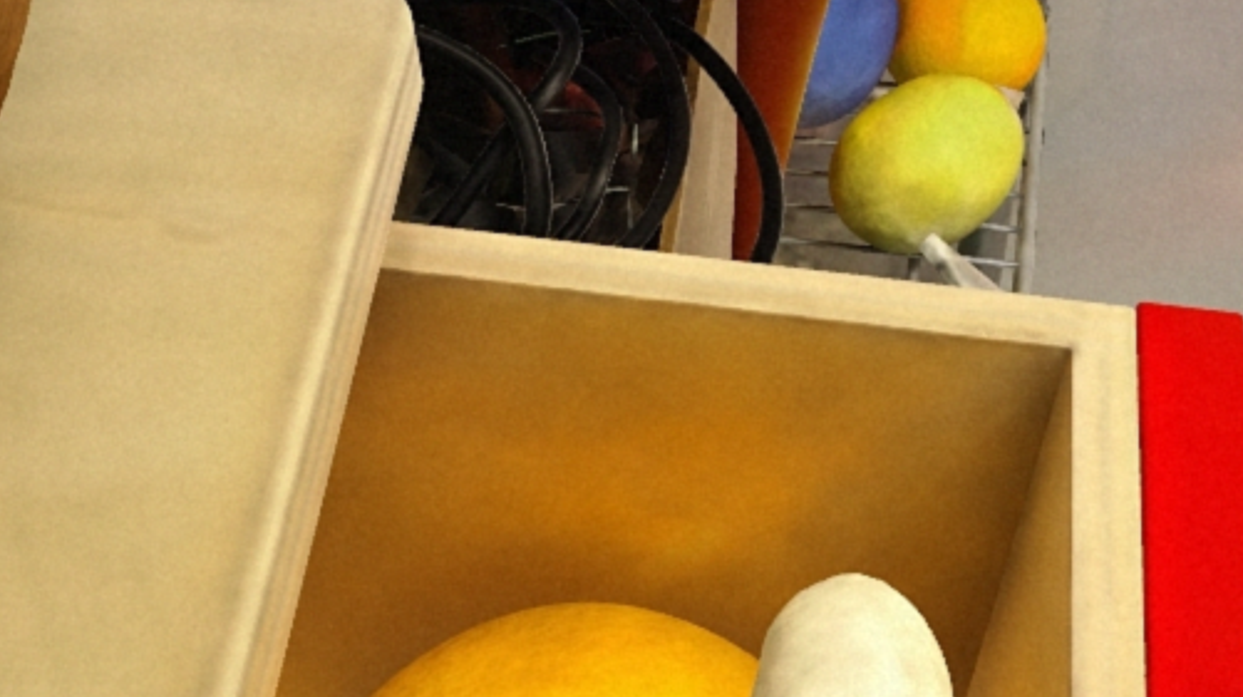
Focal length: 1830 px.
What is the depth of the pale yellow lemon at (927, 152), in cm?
72.2
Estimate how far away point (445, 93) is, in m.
0.535
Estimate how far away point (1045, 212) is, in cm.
102.0
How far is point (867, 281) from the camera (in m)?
0.157
